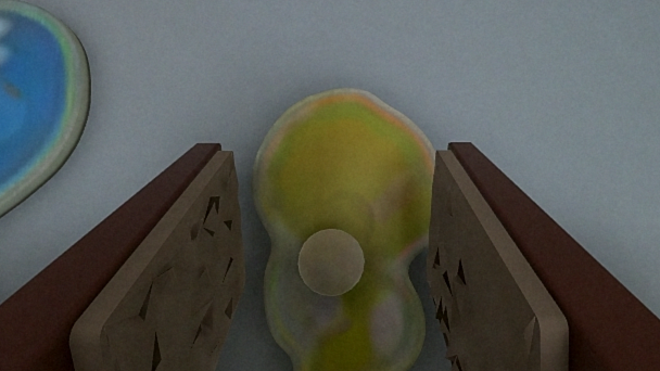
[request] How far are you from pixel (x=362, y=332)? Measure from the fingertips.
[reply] 3.3 centimeters
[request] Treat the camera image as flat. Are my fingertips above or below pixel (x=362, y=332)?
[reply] above
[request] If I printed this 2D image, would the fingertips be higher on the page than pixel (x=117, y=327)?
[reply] yes
